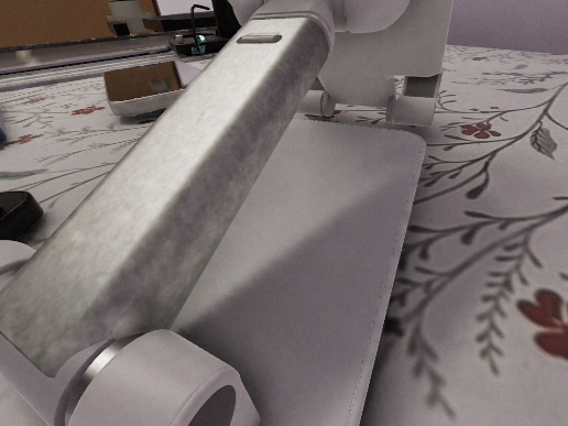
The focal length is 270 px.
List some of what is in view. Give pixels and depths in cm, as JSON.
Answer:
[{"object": "white phone stand", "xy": [218, 337], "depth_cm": 4.9}]

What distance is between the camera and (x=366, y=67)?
0.09 metres

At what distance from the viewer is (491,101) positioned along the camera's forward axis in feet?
0.44

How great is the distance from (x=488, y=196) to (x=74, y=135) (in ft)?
0.64

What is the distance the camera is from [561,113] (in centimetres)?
11.4

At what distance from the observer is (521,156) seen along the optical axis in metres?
0.09

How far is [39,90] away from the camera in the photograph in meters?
0.25

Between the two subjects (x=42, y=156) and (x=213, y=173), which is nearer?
(x=213, y=173)

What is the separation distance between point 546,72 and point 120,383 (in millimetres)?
267

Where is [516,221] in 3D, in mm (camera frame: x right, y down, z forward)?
(64, 1, 69)

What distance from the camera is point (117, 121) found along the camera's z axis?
0.17 m

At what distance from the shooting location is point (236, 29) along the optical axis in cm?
35.6

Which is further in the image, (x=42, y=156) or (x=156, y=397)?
(x=42, y=156)

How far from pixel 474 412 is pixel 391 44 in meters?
0.09

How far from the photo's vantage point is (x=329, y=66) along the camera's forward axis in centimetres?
9.7

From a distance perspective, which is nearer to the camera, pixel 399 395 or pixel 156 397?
pixel 156 397

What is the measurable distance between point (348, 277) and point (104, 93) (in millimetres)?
261

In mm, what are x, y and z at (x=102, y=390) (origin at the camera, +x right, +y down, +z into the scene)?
(-15, 14, 26)
